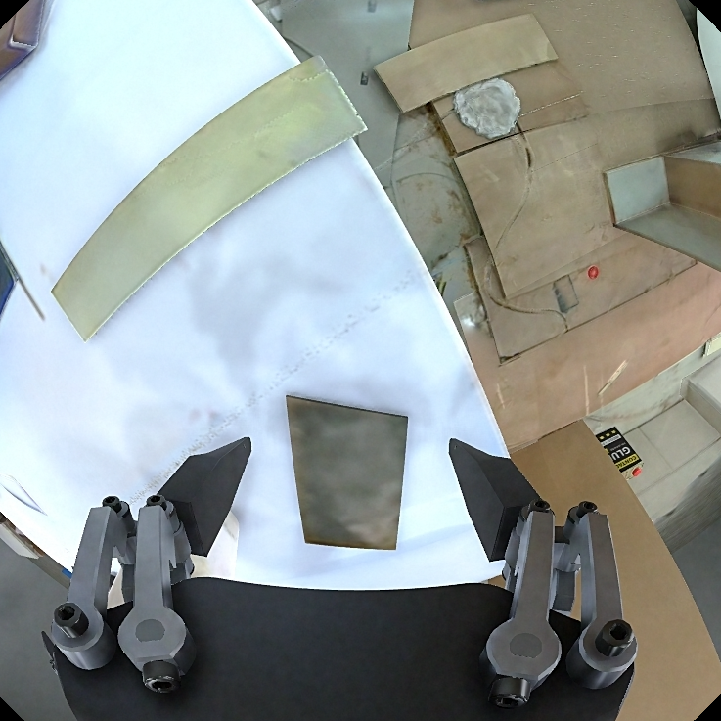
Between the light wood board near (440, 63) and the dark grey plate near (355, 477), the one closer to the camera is the dark grey plate.
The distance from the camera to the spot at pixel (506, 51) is 54.4cm.
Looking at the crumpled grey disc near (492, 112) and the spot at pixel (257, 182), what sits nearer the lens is the spot at pixel (257, 182).
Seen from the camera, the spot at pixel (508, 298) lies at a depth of 92.8cm.
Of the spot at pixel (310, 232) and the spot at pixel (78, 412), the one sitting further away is the spot at pixel (78, 412).
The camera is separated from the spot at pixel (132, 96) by 7.6cm.
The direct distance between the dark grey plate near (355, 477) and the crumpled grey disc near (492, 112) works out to 86.9cm.
